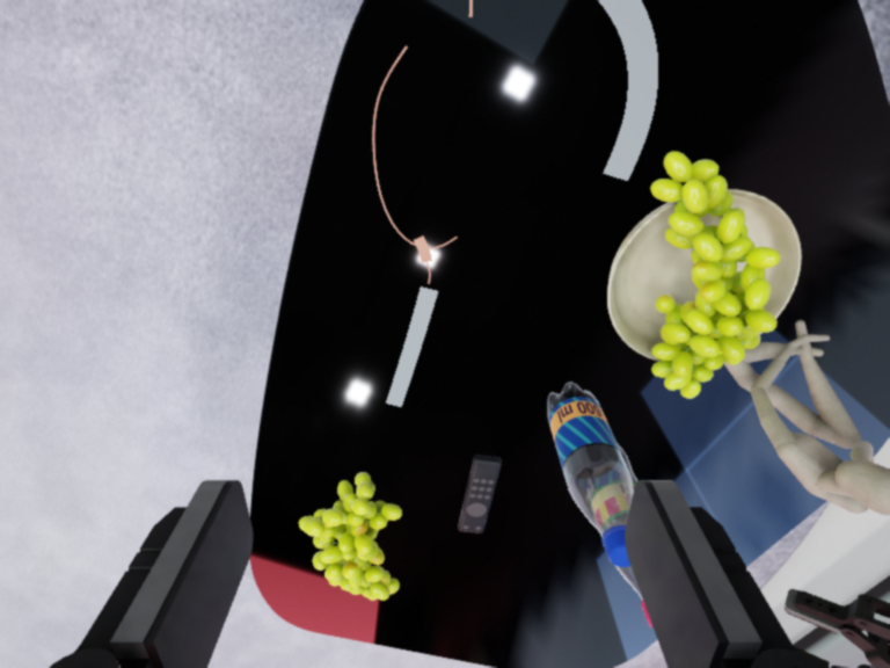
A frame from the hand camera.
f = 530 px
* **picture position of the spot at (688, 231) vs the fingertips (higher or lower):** higher
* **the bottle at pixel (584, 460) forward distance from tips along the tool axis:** 316 mm
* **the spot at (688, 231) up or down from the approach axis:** down
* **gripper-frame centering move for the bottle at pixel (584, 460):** right 140 mm, then down 267 mm
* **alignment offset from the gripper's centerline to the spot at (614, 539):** right 149 mm, then down 284 mm
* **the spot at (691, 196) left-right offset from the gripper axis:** right 216 mm
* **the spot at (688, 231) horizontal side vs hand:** right
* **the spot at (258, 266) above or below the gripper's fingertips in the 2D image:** above
